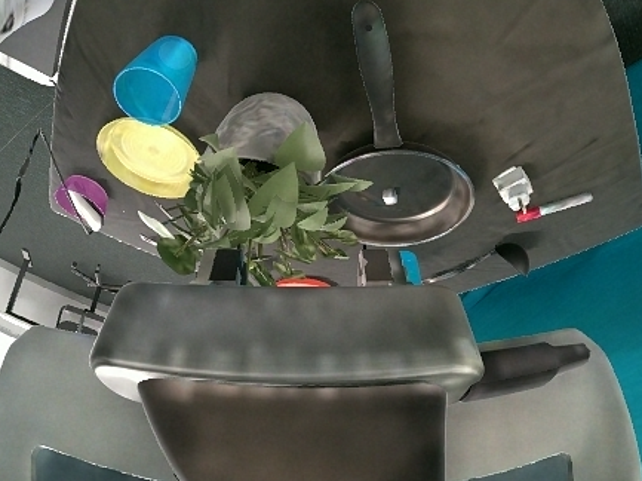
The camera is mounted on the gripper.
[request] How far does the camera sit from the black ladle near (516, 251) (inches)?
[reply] 22.9 inches.
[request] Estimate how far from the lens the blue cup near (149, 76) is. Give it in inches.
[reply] 12.6 inches.
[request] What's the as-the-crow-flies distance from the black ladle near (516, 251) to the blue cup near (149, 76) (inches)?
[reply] 25.8 inches.
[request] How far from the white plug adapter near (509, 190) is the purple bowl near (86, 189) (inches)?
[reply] 27.9 inches.
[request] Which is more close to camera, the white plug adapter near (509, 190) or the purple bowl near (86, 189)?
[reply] The white plug adapter.
